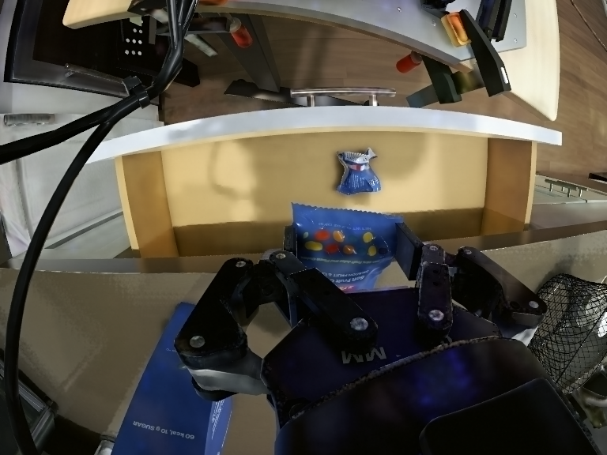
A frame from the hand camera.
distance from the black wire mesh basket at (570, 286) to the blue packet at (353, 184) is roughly 0.380 m
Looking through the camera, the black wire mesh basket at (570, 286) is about 0.243 m away.
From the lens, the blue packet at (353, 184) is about 0.362 m away.
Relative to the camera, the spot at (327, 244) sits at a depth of 0.153 m.
